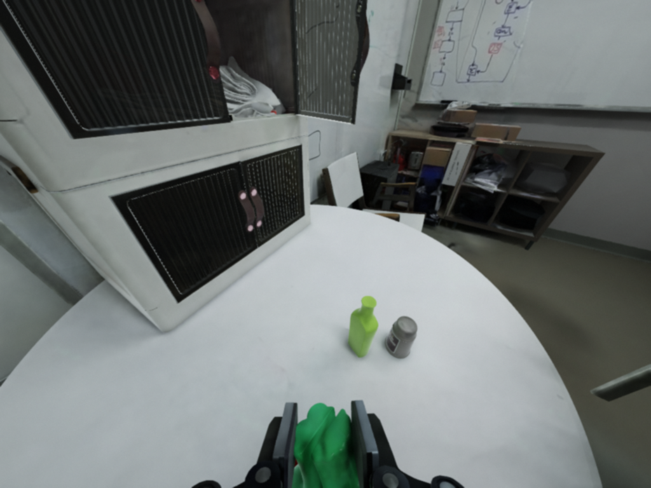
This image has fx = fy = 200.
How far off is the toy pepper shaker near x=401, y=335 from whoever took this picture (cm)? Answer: 31.9cm
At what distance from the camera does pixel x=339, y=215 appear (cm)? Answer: 74.1cm
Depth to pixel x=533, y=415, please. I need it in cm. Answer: 29.0cm
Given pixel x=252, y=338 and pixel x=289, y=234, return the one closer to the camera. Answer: pixel x=252, y=338
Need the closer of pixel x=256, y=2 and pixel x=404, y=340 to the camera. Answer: pixel x=404, y=340
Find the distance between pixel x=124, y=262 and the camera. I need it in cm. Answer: 28.1cm
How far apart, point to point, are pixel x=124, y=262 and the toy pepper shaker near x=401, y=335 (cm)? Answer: 41.4cm
